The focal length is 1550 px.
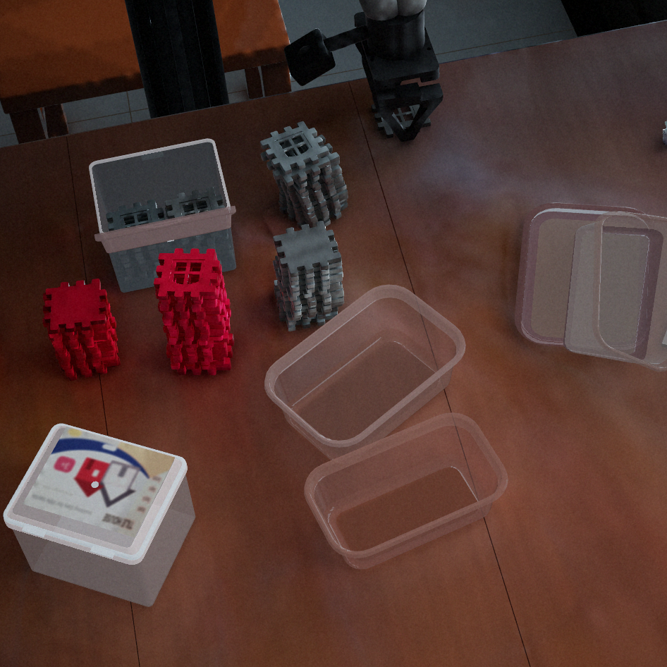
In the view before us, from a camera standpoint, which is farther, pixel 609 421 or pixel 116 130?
pixel 116 130

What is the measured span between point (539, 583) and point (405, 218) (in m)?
0.419

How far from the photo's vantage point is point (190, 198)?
1473 mm

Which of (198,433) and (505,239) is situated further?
(505,239)

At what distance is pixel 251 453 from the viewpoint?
1362mm

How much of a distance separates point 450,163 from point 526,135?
0.280 feet

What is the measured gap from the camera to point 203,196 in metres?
1.474

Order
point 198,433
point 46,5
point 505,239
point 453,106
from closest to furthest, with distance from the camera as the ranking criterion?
point 198,433, point 505,239, point 453,106, point 46,5

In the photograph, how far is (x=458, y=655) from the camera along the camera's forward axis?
1.230m

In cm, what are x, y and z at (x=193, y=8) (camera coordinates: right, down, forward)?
(-16.5, -38.3, 182.5)

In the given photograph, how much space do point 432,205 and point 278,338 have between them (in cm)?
21.7

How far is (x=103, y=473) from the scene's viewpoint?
124.9 cm

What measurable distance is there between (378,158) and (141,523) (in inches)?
20.55

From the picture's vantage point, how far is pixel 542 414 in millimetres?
1366

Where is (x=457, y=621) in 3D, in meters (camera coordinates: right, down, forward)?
(0.100, 0.232, 1.248)

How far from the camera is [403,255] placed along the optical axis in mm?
1492

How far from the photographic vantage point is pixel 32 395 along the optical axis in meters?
1.418
